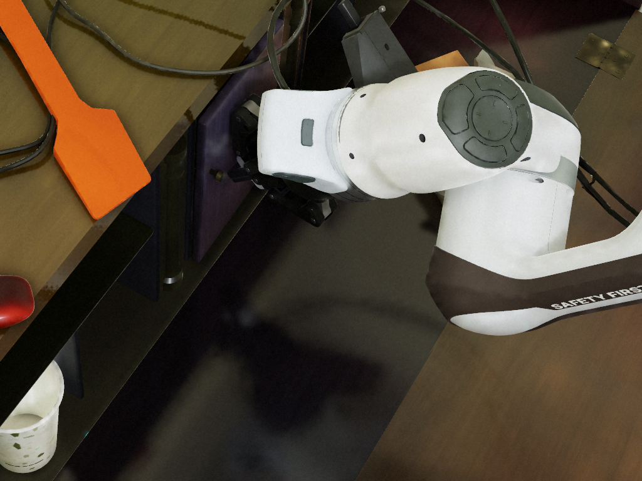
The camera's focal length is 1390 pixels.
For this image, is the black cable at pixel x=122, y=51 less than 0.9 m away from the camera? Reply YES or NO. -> NO
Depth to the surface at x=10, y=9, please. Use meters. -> 1.113 m
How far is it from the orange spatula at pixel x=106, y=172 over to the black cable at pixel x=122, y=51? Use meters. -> 0.121 m
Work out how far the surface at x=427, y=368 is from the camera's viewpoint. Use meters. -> 1.279 m
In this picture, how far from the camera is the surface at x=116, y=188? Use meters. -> 1.045 m
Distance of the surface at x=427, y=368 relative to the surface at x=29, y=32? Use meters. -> 0.470 m
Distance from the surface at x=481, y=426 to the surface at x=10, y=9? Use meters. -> 0.550 m
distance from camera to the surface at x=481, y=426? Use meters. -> 1.256 m
